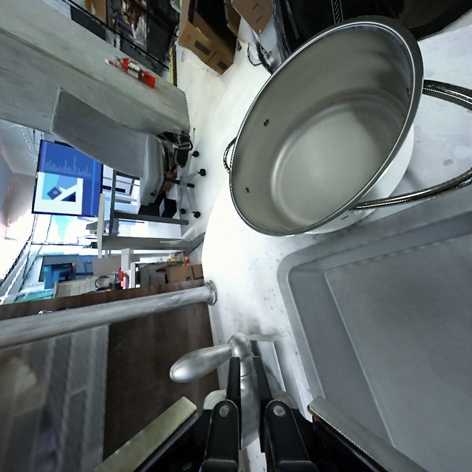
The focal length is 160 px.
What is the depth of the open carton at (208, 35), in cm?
124.1
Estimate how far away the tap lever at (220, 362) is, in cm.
14.0
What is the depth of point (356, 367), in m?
0.169
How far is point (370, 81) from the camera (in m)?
0.108
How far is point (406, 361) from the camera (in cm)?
14.7
